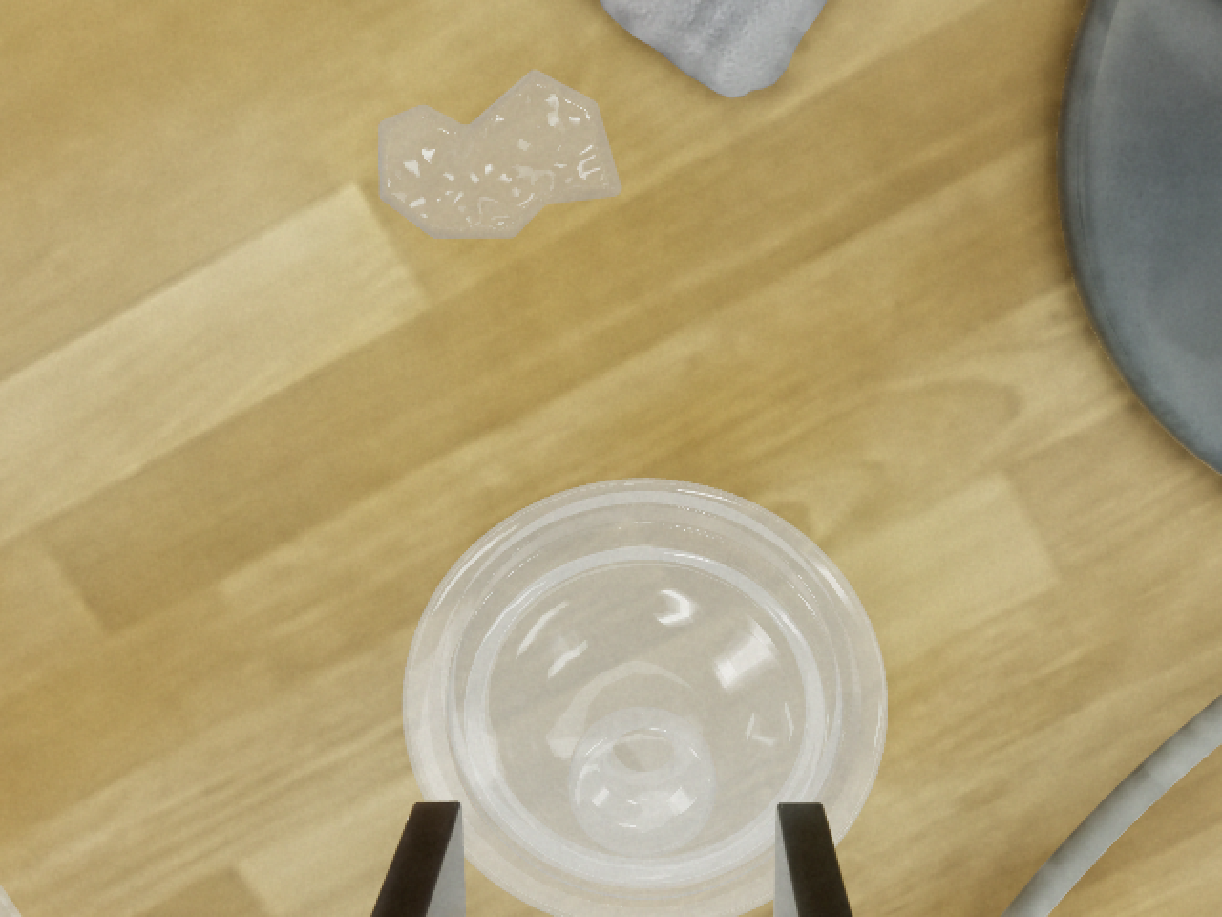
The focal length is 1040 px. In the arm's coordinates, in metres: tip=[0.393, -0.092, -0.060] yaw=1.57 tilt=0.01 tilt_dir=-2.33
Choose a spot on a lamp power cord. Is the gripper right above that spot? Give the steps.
Lamp power cord: at (1205, 728)
Going straight down, the gripper lands at: (623, 803)
Offset right in the picture ≈ 0.104 m
Offset up in the picture ≈ 0.006 m
Picture right, in the arm's axes = (cos(yaw), sin(yaw)) = (cos(1.57), sin(1.57)) = (0.001, 1.000)
Picture up, in the arm's axes = (-sin(yaw), cos(yaw)) = (-1.000, 0.001)
Move = offset right * picture right + offset up * picture up = 0.104 * (0.001, 1.000) + 0.006 * (-1.000, 0.001) = (-0.006, 0.104) m
Goal = tip + move = (0.393, -0.092) + (-0.006, 0.104) = (0.387, 0.012) m
Length of the move = sqrt((-0.006)^2 + 0.104^2) = 0.104 m
Lined up (within 0.02 m)? 0.104 >= 0.02, so no
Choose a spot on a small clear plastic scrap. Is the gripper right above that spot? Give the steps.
Small clear plastic scrap: at (436, 159)
Going straight down, the gripper lands at: (623, 803)
Offset right in the picture ≈ -0.034 m
Offset up in the picture ≈ 0.107 m
Picture right, in the arm's axes = (cos(yaw), sin(yaw)) = (cos(1.57), sin(1.57)) = (0.001, 1.000)
Picture up, in the arm's axes = (-sin(yaw), cos(yaw)) = (-1.000, 0.001)
Move = offset right * picture right + offset up * picture up = -0.034 * (0.001, 1.000) + 0.107 * (-1.000, 0.001) = (-0.107, -0.034) m
Goal = tip + move = (0.393, -0.092) + (-0.107, -0.034) = (0.286, -0.126) m
Length of the move = sqrt((-0.107)^2 + (-0.034)^2) = 0.112 m
Lined up (within 0.02 m)? 0.112 >= 0.02, so no
